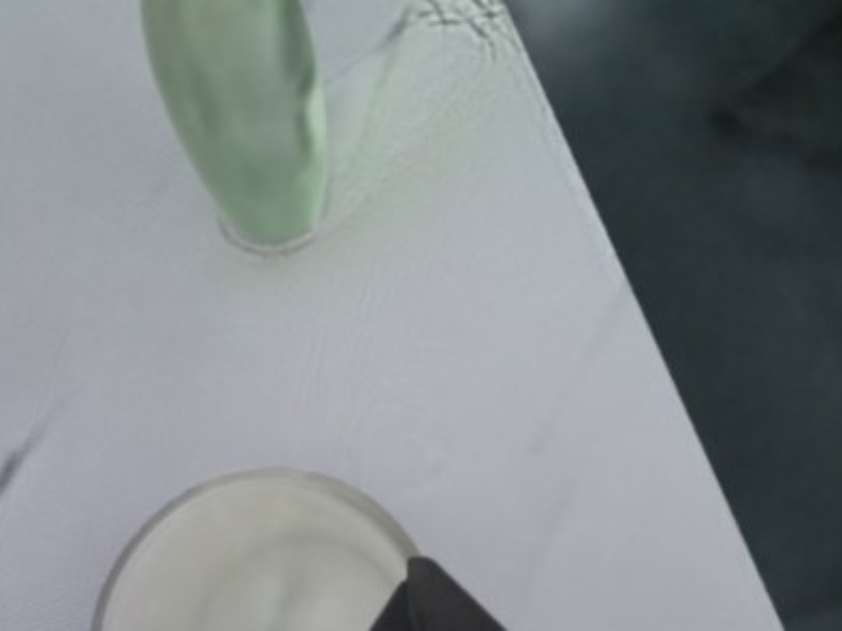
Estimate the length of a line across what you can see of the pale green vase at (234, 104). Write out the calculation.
True size ≈ 5.2 cm
Endpoints: (166, 118), (321, 87)
Size in pixels = √((321 - 166)² + (118 - 87)²) = 158 px
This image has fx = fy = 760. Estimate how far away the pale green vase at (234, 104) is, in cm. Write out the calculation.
Distance from the camera = focal length × true size / size in pixels = 760 × 5.2 / 158 = 25.0 cm
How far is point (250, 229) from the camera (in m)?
0.307
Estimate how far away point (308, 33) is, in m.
0.242
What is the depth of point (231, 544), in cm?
24.7
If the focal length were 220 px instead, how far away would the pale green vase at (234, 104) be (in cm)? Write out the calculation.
Distance from the camera = focal length × true size / size in pixels = 220 × 5.2 / 158 = 7.2 cm
